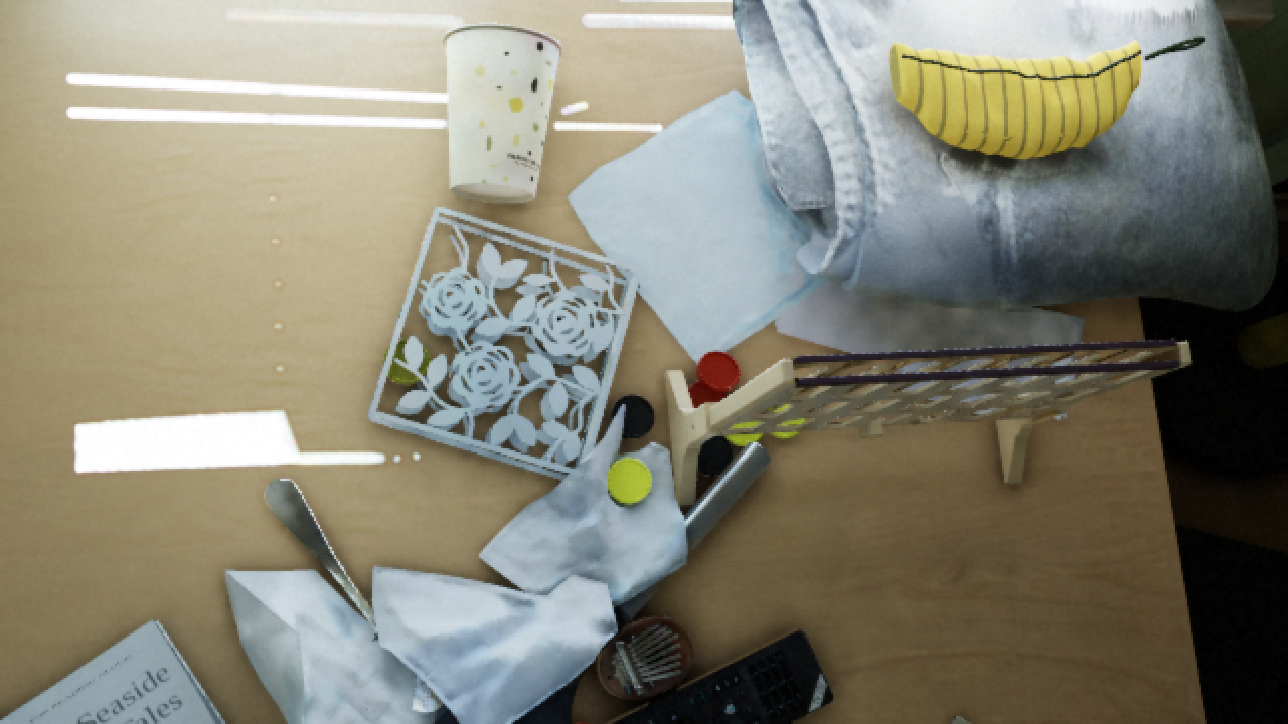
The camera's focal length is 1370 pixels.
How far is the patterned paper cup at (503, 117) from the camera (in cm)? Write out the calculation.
Physical size: about 13.1 cm
Edge pixels: (503, 24), (503, 203)
Size in the image = 203 - 24 = 179 px
Depth = focal length * physical size / size in the image = 1370 * 13.1 / 179 = 100.3 cm
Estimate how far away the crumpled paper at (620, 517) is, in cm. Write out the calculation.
Physical size: about 13.0 cm
Edge pixels: (546, 595), (672, 465)
Size in the image = sqrt((672 - 546)^2 + (595 - 465)^2) = 181 px
Depth = focal length * physical size / size in the image = 1370 * 13.0 / 181 = 98.4 cm
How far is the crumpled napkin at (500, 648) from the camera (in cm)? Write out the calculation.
Physical size: about 14.5 cm
Edge pixels: (380, 643), (599, 653)
Size in the image = sqrt((599 - 380)^2 + (653 - 643)^2) = 219 px
Depth = focal length * physical size / size in the image = 1370 * 14.5 / 219 = 90.7 cm
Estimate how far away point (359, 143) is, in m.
0.989
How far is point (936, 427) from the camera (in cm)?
103.8
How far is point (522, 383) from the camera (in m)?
0.978
